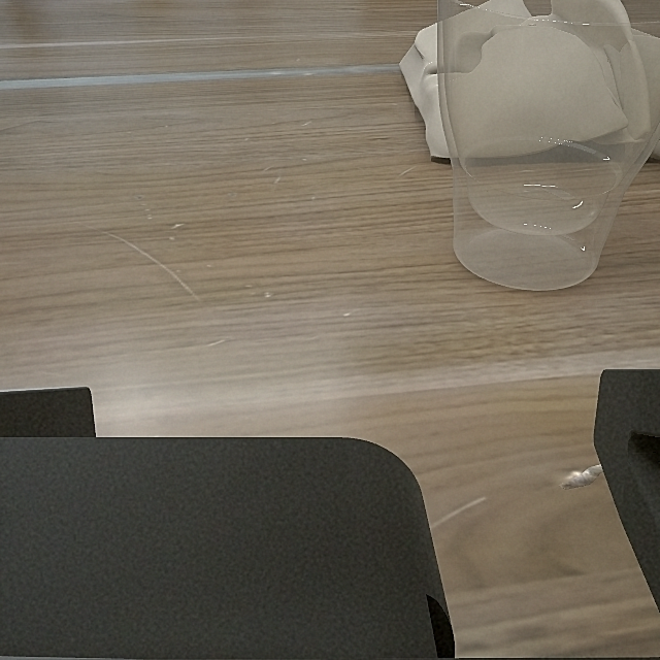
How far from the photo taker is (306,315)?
28.9cm

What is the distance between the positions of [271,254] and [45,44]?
1.254ft

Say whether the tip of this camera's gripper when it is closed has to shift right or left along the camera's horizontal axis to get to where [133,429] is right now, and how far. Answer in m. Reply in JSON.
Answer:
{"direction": "left", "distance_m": 0.064}

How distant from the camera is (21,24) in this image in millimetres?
644

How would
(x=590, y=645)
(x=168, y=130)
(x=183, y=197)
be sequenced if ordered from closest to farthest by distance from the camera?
(x=590, y=645) < (x=183, y=197) < (x=168, y=130)

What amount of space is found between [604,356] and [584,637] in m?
0.117

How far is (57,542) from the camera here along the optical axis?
0.144 ft

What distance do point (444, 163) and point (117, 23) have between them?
15.17 inches

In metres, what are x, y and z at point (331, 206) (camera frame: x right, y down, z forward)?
(0.001, -0.059, 0.365)

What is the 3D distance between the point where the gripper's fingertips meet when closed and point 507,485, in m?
0.102

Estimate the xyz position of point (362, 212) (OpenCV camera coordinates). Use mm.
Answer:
(15, -56, 360)

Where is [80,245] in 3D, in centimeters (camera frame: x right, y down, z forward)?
(-10.9, -3.7, 33.1)

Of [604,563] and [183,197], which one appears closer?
[604,563]

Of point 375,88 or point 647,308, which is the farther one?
point 375,88

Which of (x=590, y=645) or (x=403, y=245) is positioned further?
(x=403, y=245)

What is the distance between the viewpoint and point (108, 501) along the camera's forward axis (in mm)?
48

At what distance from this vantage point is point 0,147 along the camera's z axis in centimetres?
42.1

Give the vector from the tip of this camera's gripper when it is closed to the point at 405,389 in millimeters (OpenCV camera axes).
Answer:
(23, 5, 120)

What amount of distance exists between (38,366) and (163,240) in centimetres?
9.5

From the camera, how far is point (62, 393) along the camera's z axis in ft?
0.385

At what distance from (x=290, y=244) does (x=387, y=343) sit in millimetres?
83

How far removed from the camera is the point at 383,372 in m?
0.261

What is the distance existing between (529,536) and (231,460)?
171 millimetres

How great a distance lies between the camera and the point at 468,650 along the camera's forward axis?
6.94 inches

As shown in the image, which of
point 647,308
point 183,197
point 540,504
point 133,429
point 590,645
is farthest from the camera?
point 183,197

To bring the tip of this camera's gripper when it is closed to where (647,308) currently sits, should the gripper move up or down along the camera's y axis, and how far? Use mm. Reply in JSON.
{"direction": "up", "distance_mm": 23}

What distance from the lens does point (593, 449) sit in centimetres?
23.1
